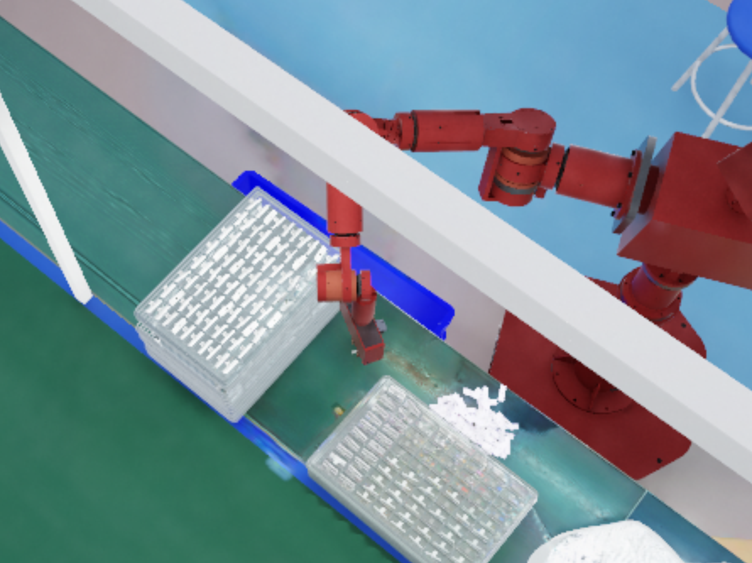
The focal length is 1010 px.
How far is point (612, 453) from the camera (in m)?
2.693
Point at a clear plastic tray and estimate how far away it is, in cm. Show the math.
Pixel: (475, 452)
Opposite edges: (344, 418), (501, 543)
Size in pixels = sqrt((501 - 344)**2 + (543 - 418)**2) = 201 px
True size ~ 38.8 cm
Distance from the camera = focal length * true size / size in pixels = 1010 * 38.8 / 201 = 195.0 cm
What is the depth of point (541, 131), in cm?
180.1
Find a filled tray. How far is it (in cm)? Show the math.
Pixel: (225, 279)
Opposite edges: (178, 351), (301, 218)
Size in pixels = sqrt((301 - 178)**2 + (351 - 218)**2) = 181 px
True size ~ 38.5 cm
Distance from the camera = focal length * true size / size in pixels = 1010 * 38.5 / 181 = 214.8 cm
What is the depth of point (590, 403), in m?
2.724
